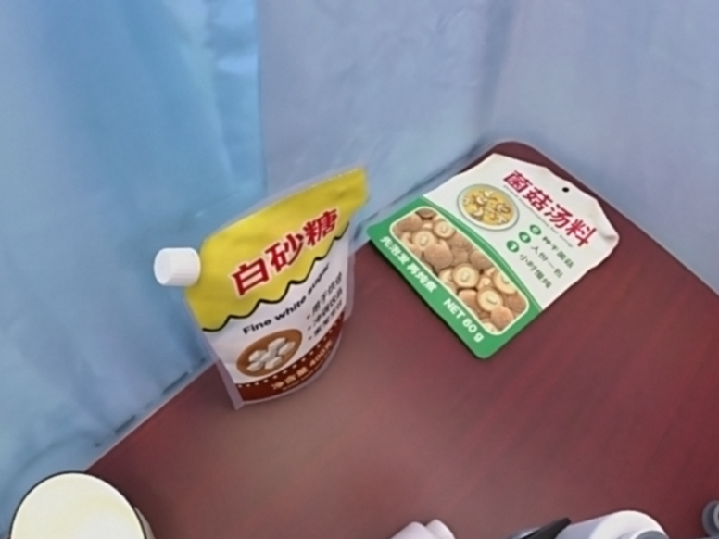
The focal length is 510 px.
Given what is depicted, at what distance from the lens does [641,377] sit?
453mm

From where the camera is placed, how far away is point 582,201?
1.837 feet

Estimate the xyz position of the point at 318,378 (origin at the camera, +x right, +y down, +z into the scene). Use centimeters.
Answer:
(-3.7, 9.5, 43.7)

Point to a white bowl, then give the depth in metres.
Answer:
(53, 531), 0.322 metres

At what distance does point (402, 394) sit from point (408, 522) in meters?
0.11

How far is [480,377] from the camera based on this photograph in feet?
1.46

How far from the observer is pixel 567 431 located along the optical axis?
0.42 meters

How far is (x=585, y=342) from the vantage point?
1.550 feet

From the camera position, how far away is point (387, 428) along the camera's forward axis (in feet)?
1.36

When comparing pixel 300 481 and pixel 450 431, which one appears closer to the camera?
pixel 300 481

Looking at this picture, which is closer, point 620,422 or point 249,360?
point 249,360

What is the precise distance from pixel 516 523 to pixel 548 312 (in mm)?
214

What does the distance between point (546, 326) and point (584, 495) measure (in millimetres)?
172

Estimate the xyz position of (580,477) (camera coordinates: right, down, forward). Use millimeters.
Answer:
(195, 185, 395)

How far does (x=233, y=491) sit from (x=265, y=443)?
0.05m

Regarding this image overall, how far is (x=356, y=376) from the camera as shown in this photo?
17.33 inches

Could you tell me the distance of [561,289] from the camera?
0.50 meters

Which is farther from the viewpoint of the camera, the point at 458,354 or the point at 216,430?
the point at 458,354
